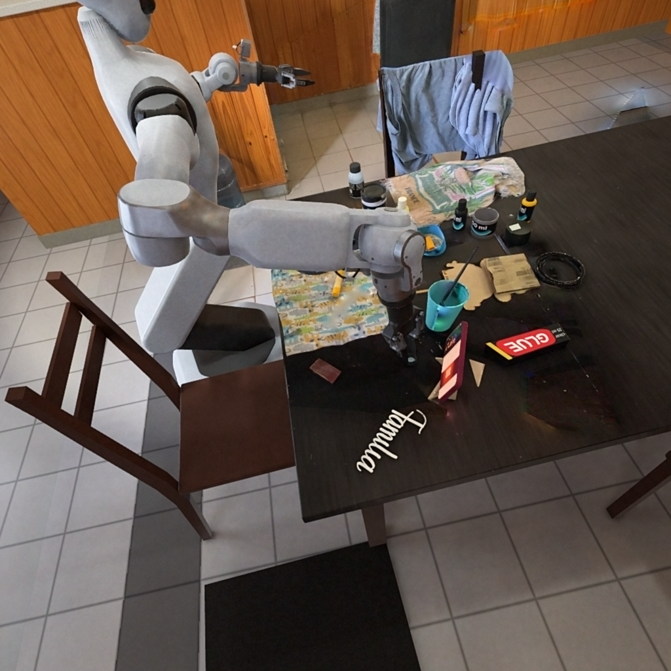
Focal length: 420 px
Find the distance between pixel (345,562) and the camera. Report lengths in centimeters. 140
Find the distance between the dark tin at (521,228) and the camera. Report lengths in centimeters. 106
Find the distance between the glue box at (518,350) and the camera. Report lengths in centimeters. 85
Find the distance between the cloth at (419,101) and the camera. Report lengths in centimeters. 152
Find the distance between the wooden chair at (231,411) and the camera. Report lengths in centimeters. 129
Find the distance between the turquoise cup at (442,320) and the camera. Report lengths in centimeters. 90
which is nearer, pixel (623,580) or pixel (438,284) pixel (438,284)
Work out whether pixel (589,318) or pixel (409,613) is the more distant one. pixel (409,613)
